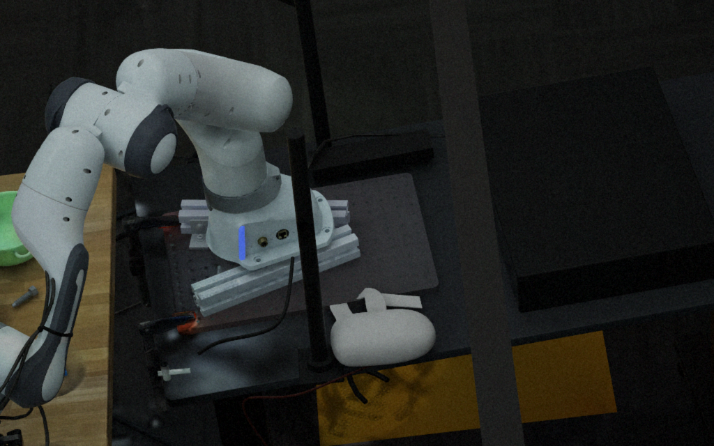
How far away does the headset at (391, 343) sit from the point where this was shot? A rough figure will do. 442 cm
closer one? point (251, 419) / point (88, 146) Point (88, 146)
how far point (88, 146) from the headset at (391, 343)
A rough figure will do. 69 cm
